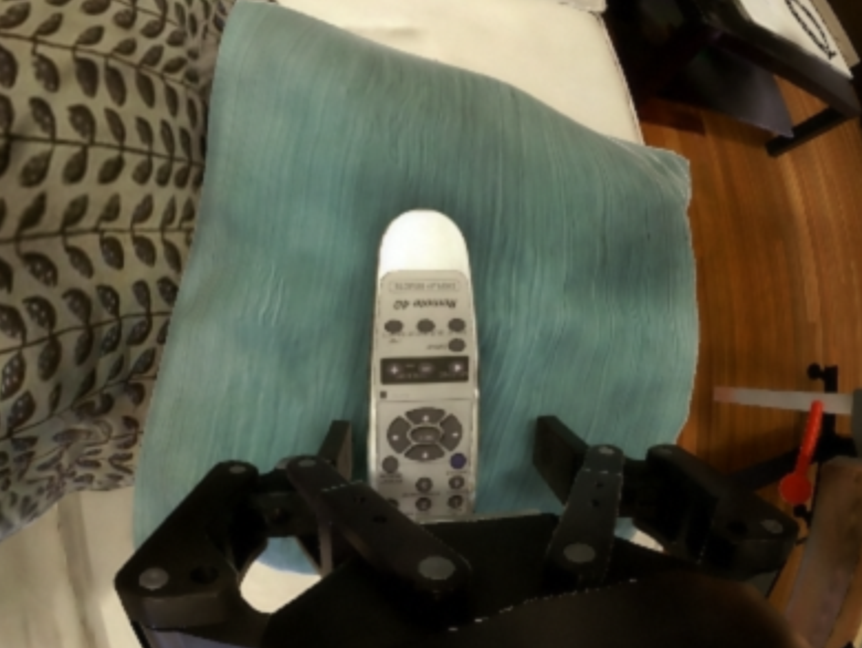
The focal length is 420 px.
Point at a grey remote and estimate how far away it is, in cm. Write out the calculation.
Location: (432, 441)
Edges: (369, 363), (479, 363)
Size in pixels = 479 - 369 = 110 px
Real size ≈ 4.3 cm
Distance = focal length × real size / size in pixels = 420 × 4.3 / 110 = 16.4 cm
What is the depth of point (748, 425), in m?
0.85
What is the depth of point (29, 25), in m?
0.10
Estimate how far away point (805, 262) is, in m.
0.93
